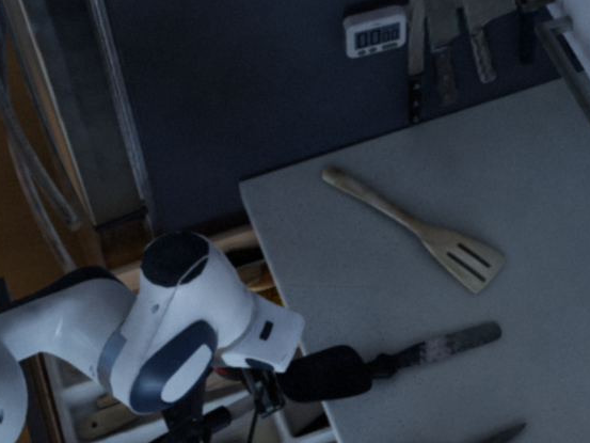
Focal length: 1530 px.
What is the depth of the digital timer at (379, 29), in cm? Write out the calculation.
Actual size ~ 8.3 cm
Edges: (343, 39), (406, 23)
Size in the image = sqrt((406 - 343)**2 + (39 - 23)**2) = 65 px
Distance = focal length * actual size / size in the image = 1530 * 8.3 / 65 = 195.4 cm
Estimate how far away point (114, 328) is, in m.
1.531
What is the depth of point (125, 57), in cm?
189.3
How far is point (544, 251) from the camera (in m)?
2.054
